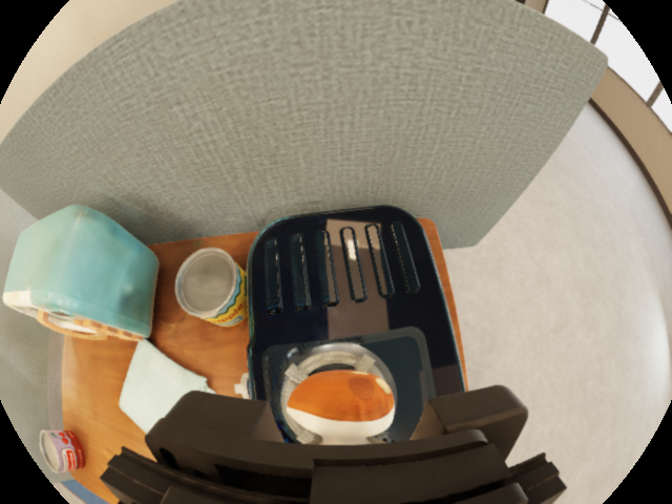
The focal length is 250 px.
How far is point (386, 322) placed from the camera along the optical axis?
19.3cm

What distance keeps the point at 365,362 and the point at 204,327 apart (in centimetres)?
18.1

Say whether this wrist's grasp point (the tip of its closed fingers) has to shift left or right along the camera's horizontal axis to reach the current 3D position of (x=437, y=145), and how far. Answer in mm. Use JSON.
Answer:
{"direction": "right", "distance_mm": 85}

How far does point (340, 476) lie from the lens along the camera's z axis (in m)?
0.026

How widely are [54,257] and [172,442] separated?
23.3 cm

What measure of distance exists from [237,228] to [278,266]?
0.117 m

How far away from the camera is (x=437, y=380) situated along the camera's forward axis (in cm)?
17.1

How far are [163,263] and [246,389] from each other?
206 millimetres

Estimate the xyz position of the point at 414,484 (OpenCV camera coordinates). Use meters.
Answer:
(0.011, 0.032, 0.023)

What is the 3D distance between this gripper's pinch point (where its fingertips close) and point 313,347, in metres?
0.079

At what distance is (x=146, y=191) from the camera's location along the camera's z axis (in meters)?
0.208

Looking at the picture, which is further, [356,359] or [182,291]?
[182,291]

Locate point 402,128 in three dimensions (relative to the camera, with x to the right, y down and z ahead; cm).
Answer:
(5.3, -9.8, 18.1)

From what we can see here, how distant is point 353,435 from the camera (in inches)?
3.80

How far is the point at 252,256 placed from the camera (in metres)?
0.218

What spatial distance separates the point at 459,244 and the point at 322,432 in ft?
1.221

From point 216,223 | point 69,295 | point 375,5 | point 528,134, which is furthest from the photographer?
point 216,223

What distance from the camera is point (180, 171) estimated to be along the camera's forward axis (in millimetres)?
195

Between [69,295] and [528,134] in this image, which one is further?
[528,134]

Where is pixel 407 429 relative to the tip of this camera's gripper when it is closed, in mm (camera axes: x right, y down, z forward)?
(51, 24, 35)

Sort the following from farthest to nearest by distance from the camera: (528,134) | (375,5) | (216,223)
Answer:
(216,223)
(528,134)
(375,5)

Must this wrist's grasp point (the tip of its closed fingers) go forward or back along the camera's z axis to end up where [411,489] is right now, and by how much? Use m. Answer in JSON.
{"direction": "back", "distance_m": 0.100}

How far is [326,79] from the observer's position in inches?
5.46

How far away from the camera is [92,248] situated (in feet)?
0.493

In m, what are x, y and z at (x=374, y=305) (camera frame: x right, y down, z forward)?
(0.031, 0.043, 0.199)

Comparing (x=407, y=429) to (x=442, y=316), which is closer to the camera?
(x=407, y=429)

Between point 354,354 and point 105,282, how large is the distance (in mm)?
227
